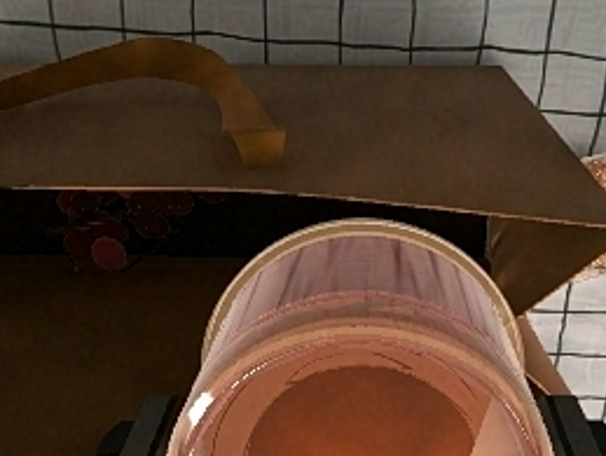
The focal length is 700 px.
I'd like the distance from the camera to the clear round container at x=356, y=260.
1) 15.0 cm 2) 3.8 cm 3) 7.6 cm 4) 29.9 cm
1)
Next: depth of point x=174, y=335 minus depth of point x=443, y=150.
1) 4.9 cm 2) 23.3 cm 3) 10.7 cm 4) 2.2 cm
3)
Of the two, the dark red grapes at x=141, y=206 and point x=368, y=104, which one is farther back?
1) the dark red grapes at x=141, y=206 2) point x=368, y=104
1)
